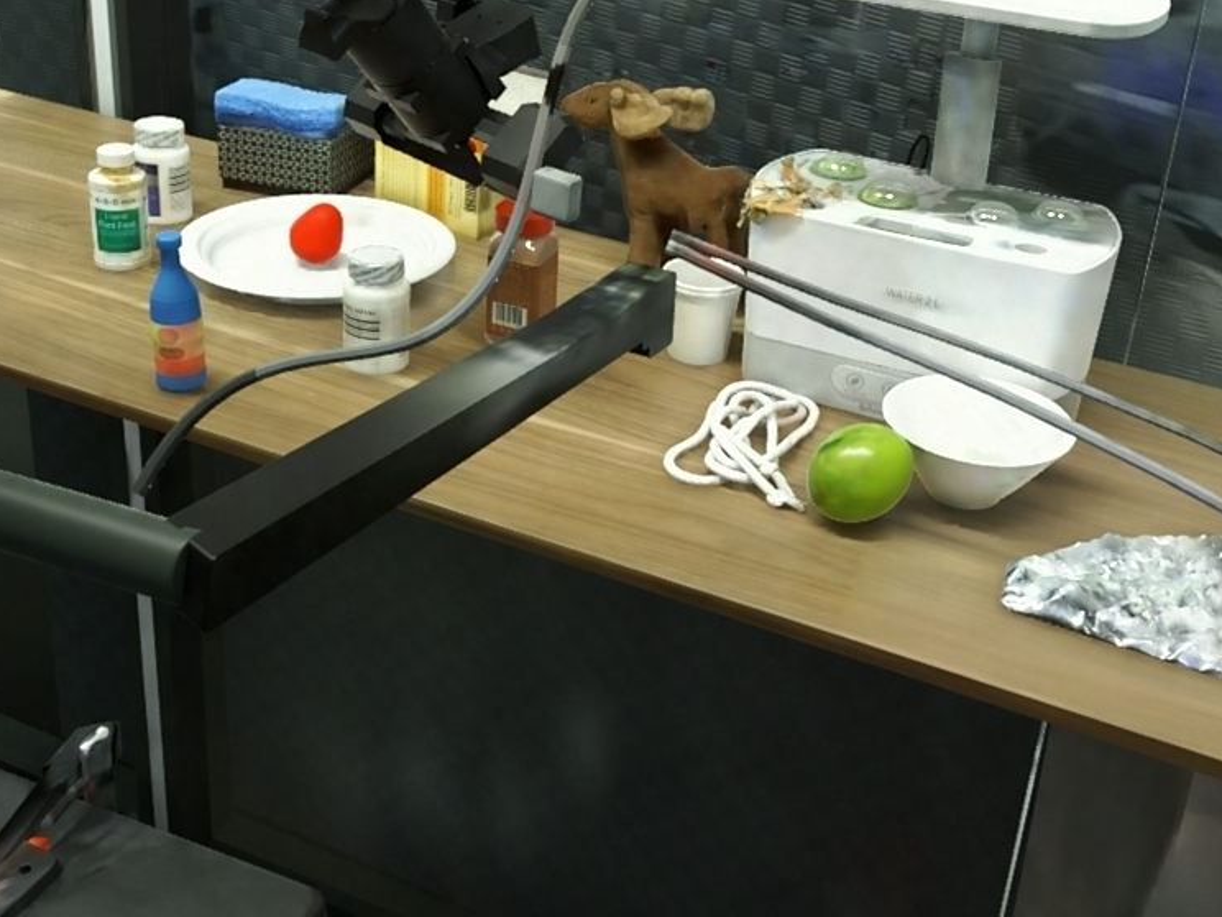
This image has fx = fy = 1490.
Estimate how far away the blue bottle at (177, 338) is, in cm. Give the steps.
True size ~ 9.9 cm
Edge pixels: (168, 250), (184, 392)
Apparent size = sqrt((184 - 168)**2 + (392 - 250)**2) = 143 px
Distance from the camera = focal length * true size / apparent size = 1490 * 9.9 / 143 = 103.2 cm
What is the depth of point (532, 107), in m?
0.966
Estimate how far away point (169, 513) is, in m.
1.731
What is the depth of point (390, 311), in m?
1.036
